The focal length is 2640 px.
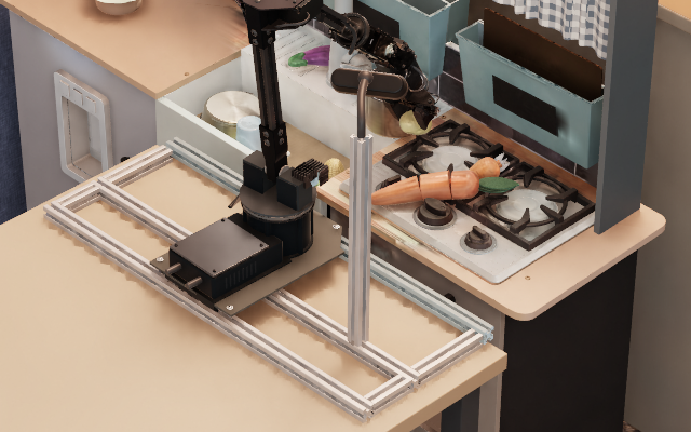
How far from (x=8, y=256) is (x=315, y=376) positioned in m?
0.489

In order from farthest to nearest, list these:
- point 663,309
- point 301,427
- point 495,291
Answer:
point 663,309 > point 495,291 > point 301,427

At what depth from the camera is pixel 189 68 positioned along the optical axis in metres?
3.810

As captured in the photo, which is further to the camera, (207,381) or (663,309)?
(663,309)

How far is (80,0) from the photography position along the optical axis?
3.956 metres

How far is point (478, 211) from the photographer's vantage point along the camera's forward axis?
3495mm

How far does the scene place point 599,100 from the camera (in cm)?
345.4

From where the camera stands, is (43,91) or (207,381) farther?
(43,91)

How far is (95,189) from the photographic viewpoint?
11.670ft

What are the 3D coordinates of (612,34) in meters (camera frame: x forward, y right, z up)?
(3.305, 0.334, 0.227)

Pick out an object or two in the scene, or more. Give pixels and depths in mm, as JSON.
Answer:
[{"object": "knob", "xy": [443, 211], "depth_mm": 3480}, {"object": "large orange carrot", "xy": [431, 181], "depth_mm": 3498}, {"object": "purple eggplant", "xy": [319, 56], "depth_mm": 3794}, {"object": "yellow oval food", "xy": [410, 126], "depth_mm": 3569}]

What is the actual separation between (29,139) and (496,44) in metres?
0.864

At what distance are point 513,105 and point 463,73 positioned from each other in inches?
3.64

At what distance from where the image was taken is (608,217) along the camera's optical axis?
348.9 cm

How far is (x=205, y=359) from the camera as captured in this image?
329.1 centimetres

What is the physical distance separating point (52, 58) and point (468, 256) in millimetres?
831

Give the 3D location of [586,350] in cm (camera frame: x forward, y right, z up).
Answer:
(360.3, 32.9, -18.3)

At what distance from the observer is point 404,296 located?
339.0cm
